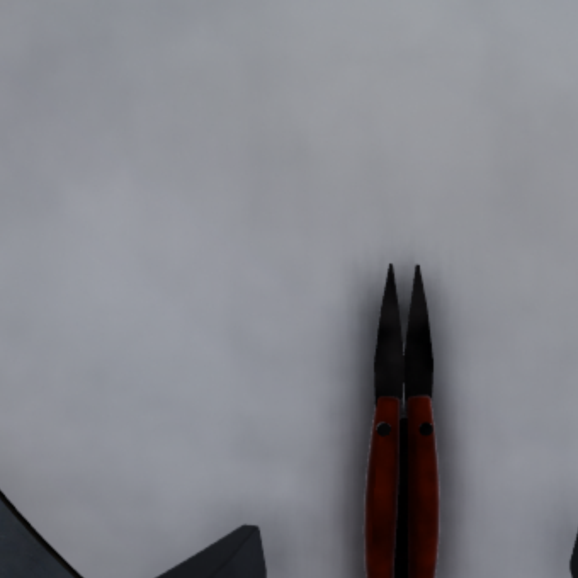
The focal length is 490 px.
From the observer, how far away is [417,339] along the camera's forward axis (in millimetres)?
104

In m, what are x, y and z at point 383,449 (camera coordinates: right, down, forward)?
(0.019, 0.034, 0.099)

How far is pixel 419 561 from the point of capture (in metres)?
0.095

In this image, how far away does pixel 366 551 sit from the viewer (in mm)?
99

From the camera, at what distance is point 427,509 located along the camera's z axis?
0.096 meters

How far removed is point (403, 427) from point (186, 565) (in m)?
0.058

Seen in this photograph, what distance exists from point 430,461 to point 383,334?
3.0 cm

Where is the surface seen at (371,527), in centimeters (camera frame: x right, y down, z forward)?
(1.6, 5.3, 9.8)

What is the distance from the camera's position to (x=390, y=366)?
104 millimetres

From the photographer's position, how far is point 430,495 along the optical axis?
0.316 ft

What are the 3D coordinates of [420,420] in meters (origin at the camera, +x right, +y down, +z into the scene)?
(0.027, 0.028, 0.099)

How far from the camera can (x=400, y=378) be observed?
0.103m

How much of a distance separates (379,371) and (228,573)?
0.055 metres

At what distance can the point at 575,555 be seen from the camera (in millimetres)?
72

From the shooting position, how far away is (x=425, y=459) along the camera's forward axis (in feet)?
0.319
